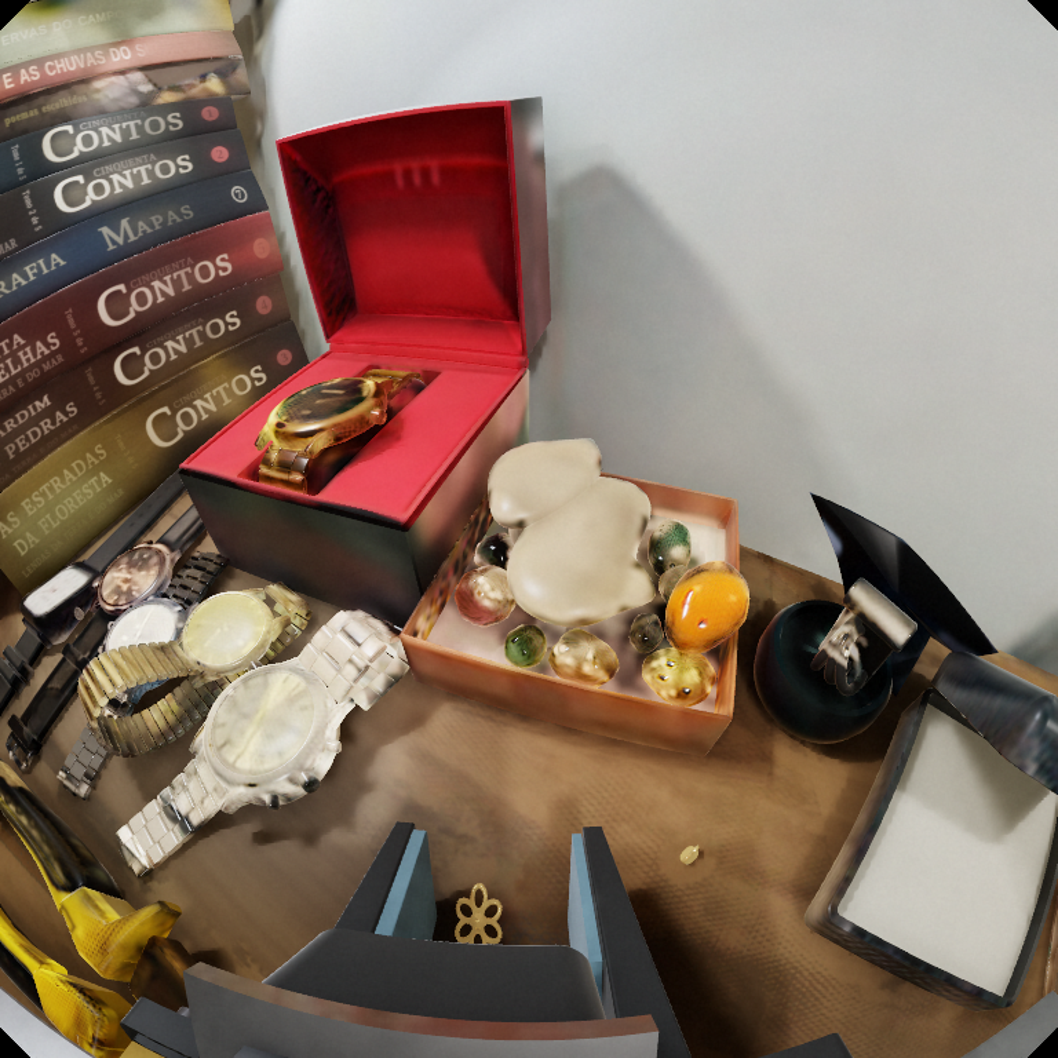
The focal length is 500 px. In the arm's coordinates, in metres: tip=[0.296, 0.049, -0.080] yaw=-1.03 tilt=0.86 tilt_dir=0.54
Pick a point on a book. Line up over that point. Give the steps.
Book: pixel (227, 154)
Going straight down, the gripper lands at: (501, 886)
Error right in the picture ≈ -0.172 m
Error up in the picture ≈ 0.281 m
Picture right, in the arm's axes = (cos(yaw), sin(yaw)) = (cos(-1.03), sin(-1.03)) = (0.515, -0.857)
Picture up, in the arm's axes = (-sin(yaw), cos(yaw)) = (0.857, 0.515)
Move = error right × picture right + error up × picture up = -0.172 × (0.515, -0.857) + 0.281 × (0.857, 0.515) = (0.152, 0.292) m
Target = tip + move = (0.296, 0.049) + (0.152, 0.292) = (0.448, 0.341) m
Distance to move = √(0.152² + 0.292²) = 0.329 m
Already lined up (within 0.02 m)? 0.329 ≥ 0.02, so no
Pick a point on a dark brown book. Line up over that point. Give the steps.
Dark brown book: pixel (75, 400)
Going straight down, the gripper lands at: (501, 886)
Error right in the picture ≈ -0.218 m
Error up in the picture ≈ 0.152 m
Picture right, in the arm's axes = (cos(yaw), sin(yaw)) = (cos(-1.03), sin(-1.03)) = (0.515, -0.857)
Picture up, in the arm's axes = (-sin(yaw), cos(yaw)) = (0.857, 0.515)
Move = error right × picture right + error up × picture up = -0.218 × (0.515, -0.857) + 0.152 × (0.857, 0.515) = (0.018, 0.265) m
Target = tip + move = (0.296, 0.049) + (0.018, 0.265) = (0.314, 0.314) m
Distance to move = √(0.018² + 0.265²) = 0.266 m
Already lined up (within 0.02 m)? 0.266 ≥ 0.02, so no
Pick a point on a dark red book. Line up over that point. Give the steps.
Dark red book: pixel (178, 269)
Going straight down, the gripper lands at: (501, 886)
Error right in the picture ≈ -0.186 m
Error up in the picture ≈ 0.228 m
Picture right, in the arm's axes = (cos(yaw), sin(yaw)) = (cos(-1.03), sin(-1.03)) = (0.515, -0.857)
Picture up, in the arm's axes = (-sin(yaw), cos(yaw)) = (0.857, 0.515)
Move = error right × picture right + error up × picture up = -0.186 × (0.515, -0.857) + 0.228 × (0.857, 0.515) = (0.100, 0.277) m
Target = tip + move = (0.296, 0.049) + (0.100, 0.277) = (0.396, 0.326) m
Distance to move = √(0.100² + 0.277²) = 0.294 m
Already lined up (within 0.02 m)? 0.294 ≥ 0.02, so no
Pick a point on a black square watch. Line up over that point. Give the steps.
Black square watch: pixel (54, 609)
Going straight down, the gripper lands at: (501, 886)
Error right in the picture ≈ -0.192 m
Error up in the picture ≈ 0.065 m
Picture right, in the arm's axes = (cos(yaw), sin(yaw)) = (cos(-1.03), sin(-1.03)) = (0.515, -0.857)
Picture up, in the arm's axes = (-sin(yaw), cos(yaw)) = (0.857, 0.515)
Move = error right × picture right + error up × picture up = -0.192 × (0.515, -0.857) + 0.065 × (0.857, 0.515) = (-0.043, 0.198) m
Target = tip + move = (0.296, 0.049) + (-0.043, 0.198) = (0.253, 0.247) m
Distance to move = √((-0.043)² + 0.198²) = 0.203 m
Already lined up (within 0.02 m)? 0.203 ≥ 0.02, so no
